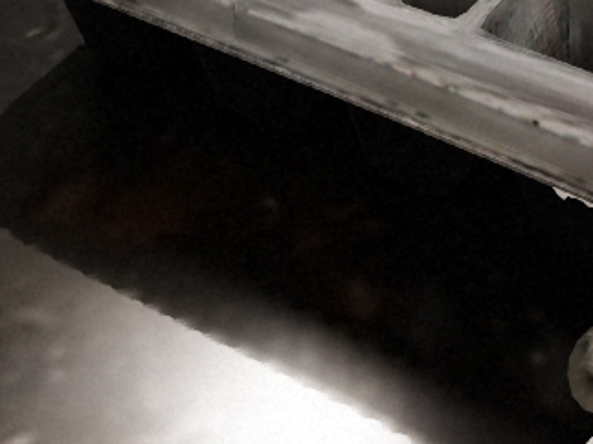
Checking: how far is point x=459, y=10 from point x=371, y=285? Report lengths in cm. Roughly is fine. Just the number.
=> 4
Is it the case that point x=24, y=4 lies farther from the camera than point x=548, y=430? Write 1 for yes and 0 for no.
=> 1
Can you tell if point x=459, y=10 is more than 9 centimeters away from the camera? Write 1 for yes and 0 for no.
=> 1
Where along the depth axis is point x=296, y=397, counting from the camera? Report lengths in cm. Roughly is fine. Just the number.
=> 18
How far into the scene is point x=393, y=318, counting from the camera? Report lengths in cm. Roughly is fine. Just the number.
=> 19
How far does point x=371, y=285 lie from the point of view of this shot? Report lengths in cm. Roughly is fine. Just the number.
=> 19
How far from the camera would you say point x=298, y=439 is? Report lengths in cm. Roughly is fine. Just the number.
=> 18
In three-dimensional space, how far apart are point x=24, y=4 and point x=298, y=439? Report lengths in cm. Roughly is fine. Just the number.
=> 11
